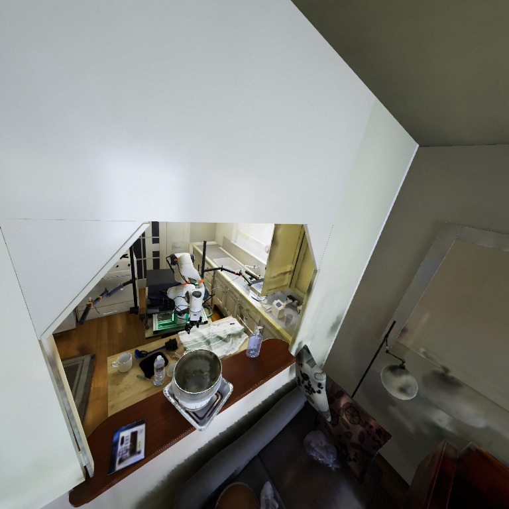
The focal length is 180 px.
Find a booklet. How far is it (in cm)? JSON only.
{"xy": [124, 442], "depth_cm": 84.6}
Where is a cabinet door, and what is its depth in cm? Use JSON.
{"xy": [290, 234], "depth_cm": 176.7}
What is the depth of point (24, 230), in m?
0.379
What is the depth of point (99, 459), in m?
0.787
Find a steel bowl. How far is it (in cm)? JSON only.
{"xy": [197, 364], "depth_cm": 111.9}
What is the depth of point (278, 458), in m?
1.341
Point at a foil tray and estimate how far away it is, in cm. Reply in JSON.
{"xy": [225, 388], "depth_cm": 110.6}
